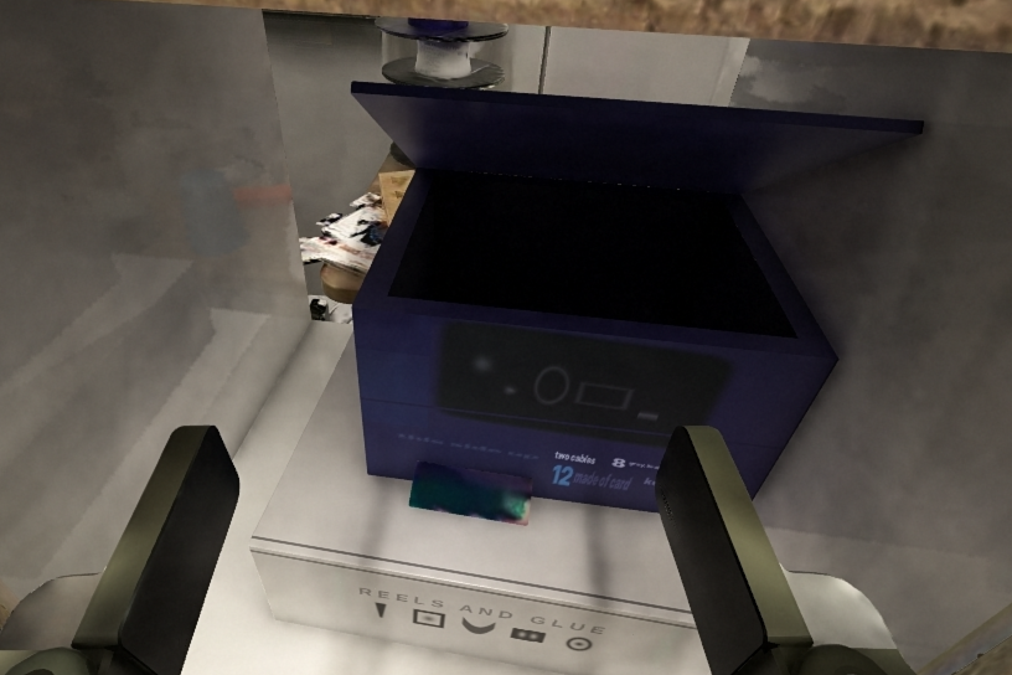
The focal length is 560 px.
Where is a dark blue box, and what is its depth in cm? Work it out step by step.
Pixel: (506, 345)
Edge pixels: (356, 297), (820, 329)
Size in pixels = √((820 - 356)² + (329 - 297)²) = 465 px
True size ≈ 17.7 cm
Distance = focal length × true size / size in pixels = 560 × 17.7 / 465 = 21.3 cm
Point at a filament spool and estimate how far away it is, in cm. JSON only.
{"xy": [414, 70], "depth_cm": 91.0}
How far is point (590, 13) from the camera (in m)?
0.062
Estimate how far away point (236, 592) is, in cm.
29.9
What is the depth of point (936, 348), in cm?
15.4
